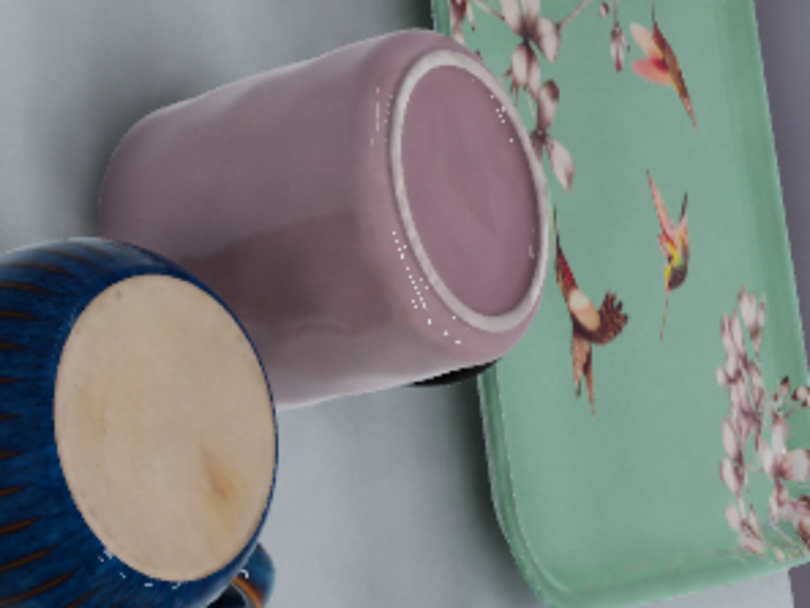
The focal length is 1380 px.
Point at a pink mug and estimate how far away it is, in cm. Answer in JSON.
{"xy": [358, 211], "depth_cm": 30.8}
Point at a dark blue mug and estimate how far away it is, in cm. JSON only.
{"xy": [94, 393], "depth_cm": 26.2}
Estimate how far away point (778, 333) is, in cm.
69.7
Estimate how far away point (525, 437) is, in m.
0.500
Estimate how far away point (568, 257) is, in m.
0.547
